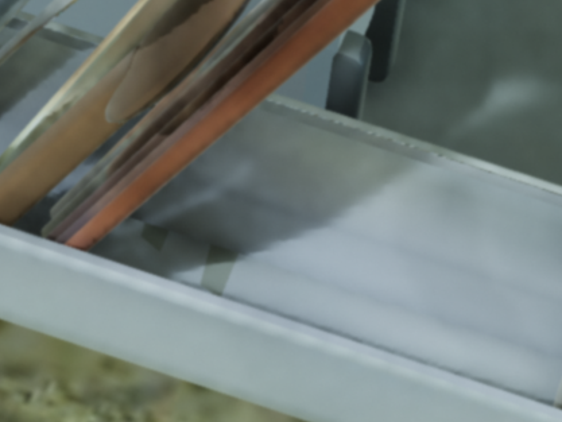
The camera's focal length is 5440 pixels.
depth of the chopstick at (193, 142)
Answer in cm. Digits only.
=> 109.5
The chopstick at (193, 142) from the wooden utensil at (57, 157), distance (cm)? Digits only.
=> 4.5
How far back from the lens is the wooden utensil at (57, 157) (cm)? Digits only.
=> 112.9
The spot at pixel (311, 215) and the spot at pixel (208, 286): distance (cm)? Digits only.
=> 2.7
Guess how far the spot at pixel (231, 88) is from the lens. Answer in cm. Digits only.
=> 108.7
